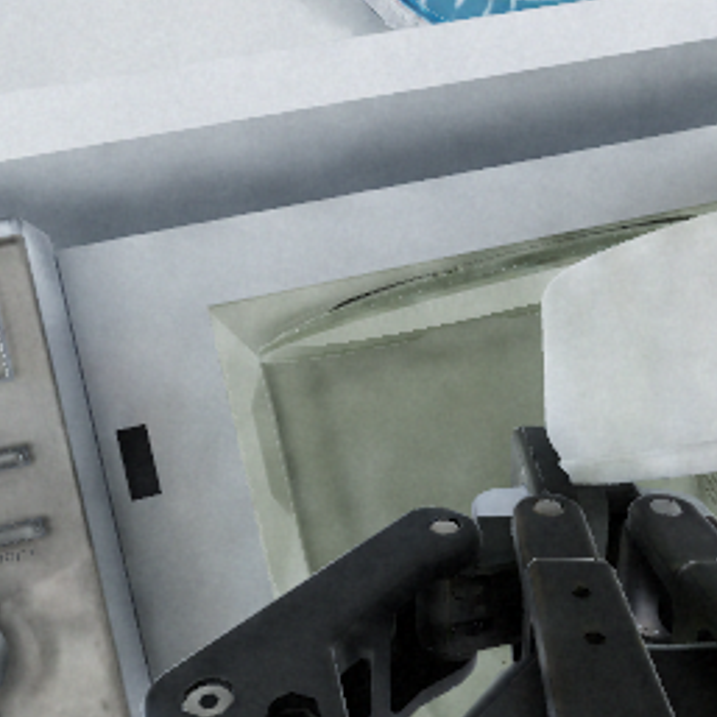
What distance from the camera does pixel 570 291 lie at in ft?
0.472

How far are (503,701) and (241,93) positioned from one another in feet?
0.608

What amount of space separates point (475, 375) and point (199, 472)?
1.165 feet

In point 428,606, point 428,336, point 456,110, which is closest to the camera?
point 428,606

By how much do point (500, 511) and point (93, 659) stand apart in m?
0.144

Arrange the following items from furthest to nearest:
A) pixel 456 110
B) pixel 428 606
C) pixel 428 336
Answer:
pixel 428 336
pixel 456 110
pixel 428 606

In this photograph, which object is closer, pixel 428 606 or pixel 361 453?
pixel 428 606

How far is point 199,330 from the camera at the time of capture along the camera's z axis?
0.253 metres

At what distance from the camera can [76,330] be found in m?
0.250

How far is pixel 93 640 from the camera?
218 millimetres

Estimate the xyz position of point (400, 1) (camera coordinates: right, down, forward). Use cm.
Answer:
(3.4, -28.2, 58.4)

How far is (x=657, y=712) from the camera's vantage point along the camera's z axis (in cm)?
7.3

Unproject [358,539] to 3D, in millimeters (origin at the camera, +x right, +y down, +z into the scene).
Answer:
(1, 137, 562)

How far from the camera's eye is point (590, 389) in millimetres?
137

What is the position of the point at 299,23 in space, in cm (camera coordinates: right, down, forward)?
(-4.7, -27.3, 60.6)

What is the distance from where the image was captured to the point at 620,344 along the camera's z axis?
13.1cm

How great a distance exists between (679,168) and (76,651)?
0.845 ft

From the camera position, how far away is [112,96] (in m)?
0.216

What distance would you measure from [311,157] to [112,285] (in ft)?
0.268

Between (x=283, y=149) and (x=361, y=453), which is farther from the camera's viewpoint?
(x=361, y=453)

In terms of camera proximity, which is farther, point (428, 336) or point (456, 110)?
point (428, 336)

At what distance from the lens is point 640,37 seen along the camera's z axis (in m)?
0.232

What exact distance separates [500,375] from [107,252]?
0.381m
